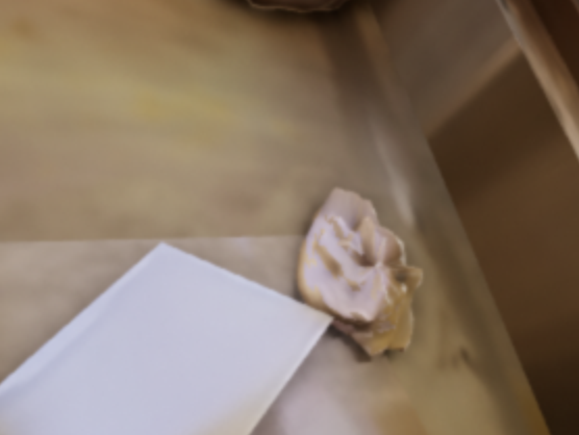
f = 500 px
point (496, 48) farther than point (119, 215) by (centimeters):
4.1
point (150, 184) depth from viewpoint (centimeters):
19.3
point (105, 161) farther than point (200, 415) by (centimeters):
4.9
